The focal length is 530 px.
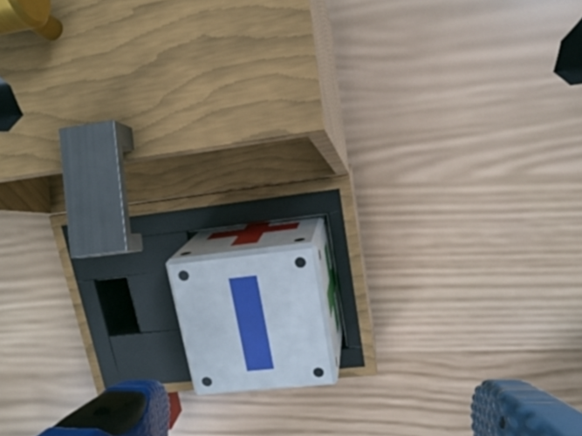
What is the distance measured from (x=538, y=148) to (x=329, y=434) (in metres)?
0.150

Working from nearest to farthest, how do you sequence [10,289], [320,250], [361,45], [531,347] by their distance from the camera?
[320,250] → [361,45] → [531,347] → [10,289]

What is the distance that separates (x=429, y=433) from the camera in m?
0.232

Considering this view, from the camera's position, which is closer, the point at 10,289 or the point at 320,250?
the point at 320,250

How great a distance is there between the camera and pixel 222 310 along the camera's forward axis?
0.168 m

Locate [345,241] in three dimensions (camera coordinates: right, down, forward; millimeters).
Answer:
(19, 8, 186)

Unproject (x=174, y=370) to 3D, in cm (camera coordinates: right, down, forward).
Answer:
(-4.5, 5.9, 20.8)

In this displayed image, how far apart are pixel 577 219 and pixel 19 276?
23.5 centimetres

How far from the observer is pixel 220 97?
10.9 centimetres

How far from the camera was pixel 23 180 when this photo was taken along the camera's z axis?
181 mm

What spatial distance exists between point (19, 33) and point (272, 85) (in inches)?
2.29

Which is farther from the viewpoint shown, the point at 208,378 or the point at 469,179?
the point at 469,179

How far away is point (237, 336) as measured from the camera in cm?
16.9

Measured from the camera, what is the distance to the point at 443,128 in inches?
7.85

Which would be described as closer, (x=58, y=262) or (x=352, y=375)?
(x=352, y=375)

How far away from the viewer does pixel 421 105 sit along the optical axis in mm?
199

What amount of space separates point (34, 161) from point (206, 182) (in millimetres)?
73

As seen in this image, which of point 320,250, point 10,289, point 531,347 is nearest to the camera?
point 320,250

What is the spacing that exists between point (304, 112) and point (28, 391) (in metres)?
0.221

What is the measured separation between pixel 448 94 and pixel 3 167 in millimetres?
149

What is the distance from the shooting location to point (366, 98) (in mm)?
201

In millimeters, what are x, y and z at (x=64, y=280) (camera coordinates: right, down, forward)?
(-100, 27, 237)

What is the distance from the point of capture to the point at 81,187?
0.105 metres
